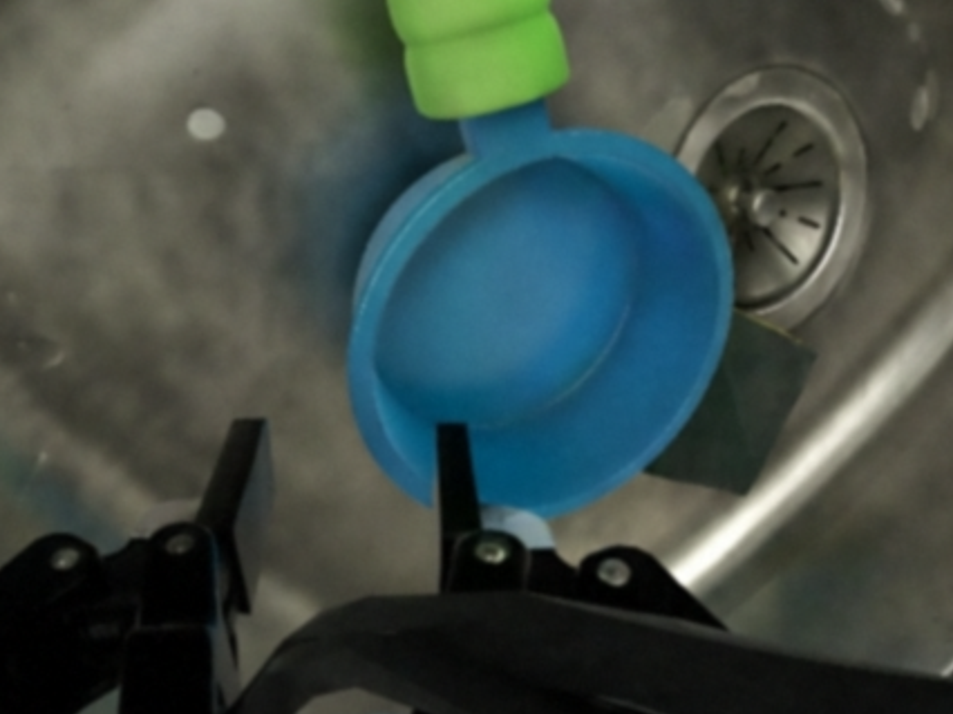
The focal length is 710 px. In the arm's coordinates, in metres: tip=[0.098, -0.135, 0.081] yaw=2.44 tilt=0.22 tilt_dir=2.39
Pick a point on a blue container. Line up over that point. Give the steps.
Blue container: at (506, 298)
Going straight down, the gripper lands at: (311, 318)
Gap right in the image ~ 0.064 m
Gap up in the image ~ 0.002 m
Image right, in the arm's axes = (cos(yaw), sin(yaw)) = (cos(2.44), sin(2.44)) = (-0.764, 0.645)
Image up, in the arm's axes = (-sin(yaw), cos(yaw)) = (-0.645, -0.764)
Move = gap right * image right + gap up * image up = 0.064 * (-0.764, 0.645) + 0.002 * (-0.645, -0.764) = (-0.050, 0.040) m
New position = tip + move = (0.098, -0.135) + (-0.050, 0.040) = (0.048, -0.095) m
Length of the move = sqrt((-0.050)**2 + 0.040**2) = 0.064 m
Lined up before moving (within 0.02 m)? 0.064 >= 0.02, so no
